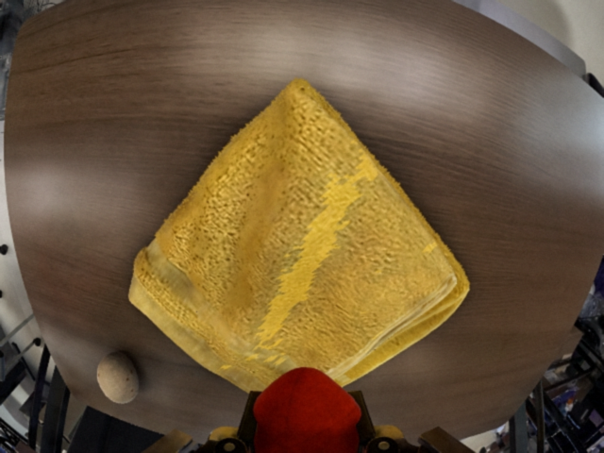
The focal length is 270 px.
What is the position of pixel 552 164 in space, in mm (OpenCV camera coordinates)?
(197, -49, 147)

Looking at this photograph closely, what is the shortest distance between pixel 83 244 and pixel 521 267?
0.348m

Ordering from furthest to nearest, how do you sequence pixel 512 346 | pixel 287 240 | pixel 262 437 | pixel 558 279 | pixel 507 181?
1. pixel 512 346
2. pixel 558 279
3. pixel 507 181
4. pixel 287 240
5. pixel 262 437

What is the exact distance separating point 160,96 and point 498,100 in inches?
8.47

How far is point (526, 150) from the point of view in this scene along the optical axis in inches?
5.71

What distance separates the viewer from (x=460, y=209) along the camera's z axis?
0.158 meters

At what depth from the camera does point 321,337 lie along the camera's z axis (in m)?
0.166

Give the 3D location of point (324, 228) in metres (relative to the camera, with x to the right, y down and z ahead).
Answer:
(0.010, 0.001, 0.128)

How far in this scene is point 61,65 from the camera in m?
0.121

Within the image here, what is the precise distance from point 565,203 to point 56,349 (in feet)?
1.753

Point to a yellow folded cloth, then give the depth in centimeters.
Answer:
(254, 286), 14.2 centimeters

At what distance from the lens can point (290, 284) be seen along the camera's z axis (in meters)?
0.144

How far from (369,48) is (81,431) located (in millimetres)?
1418

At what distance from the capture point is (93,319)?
0.599ft

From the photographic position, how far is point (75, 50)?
0.119 meters

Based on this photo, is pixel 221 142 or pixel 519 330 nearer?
pixel 221 142

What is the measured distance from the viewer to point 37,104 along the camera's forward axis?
0.127 m

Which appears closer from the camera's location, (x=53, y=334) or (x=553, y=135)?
(x=553, y=135)
